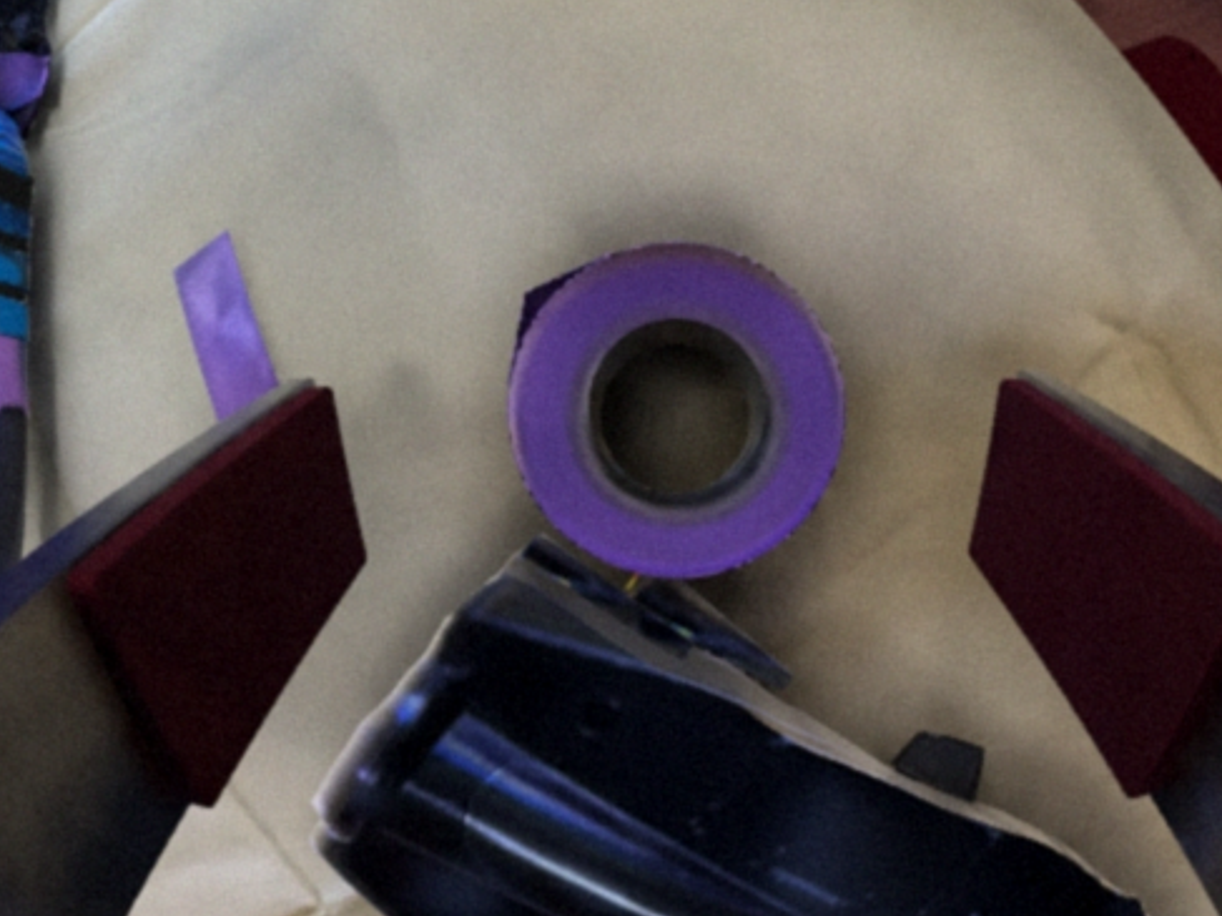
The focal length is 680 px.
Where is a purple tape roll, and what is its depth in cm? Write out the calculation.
Pixel: (613, 297)
Endpoints: (507, 409), (844, 409)
Span in pixels = 844 − 507 = 337 px
Real span ≈ 4.4 cm
Depth = focal length × real span / span in pixels = 680 × 4.4 / 337 = 8.9 cm
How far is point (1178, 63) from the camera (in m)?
0.489
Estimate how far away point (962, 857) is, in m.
0.080
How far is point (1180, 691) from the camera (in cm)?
3.7
